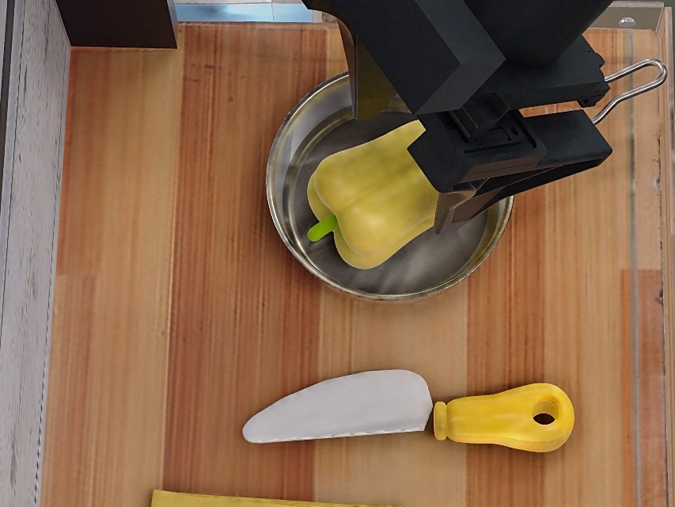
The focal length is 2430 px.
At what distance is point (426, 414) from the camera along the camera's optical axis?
962mm

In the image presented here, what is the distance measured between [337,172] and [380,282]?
0.058 m

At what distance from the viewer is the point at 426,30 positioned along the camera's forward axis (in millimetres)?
762

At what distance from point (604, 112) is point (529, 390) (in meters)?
0.116

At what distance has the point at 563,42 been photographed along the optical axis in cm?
84.4

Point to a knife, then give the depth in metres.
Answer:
(312, 417), 0.966 metres

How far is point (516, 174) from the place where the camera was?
0.896 m

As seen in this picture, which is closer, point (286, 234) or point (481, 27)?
point (481, 27)

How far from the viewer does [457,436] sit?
95.6 centimetres

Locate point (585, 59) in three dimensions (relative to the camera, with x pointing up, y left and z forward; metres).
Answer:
(0.070, -0.090, 0.878)

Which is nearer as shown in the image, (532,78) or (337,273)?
(532,78)

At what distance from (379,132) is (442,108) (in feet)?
0.745

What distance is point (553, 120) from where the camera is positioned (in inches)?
34.84

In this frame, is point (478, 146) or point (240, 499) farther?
point (240, 499)

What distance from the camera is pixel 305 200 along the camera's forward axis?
99.7 cm

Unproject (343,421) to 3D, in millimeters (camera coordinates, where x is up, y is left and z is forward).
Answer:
(-67, -2, 964)

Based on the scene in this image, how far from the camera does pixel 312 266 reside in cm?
96.0

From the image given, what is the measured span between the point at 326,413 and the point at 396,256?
7.3cm
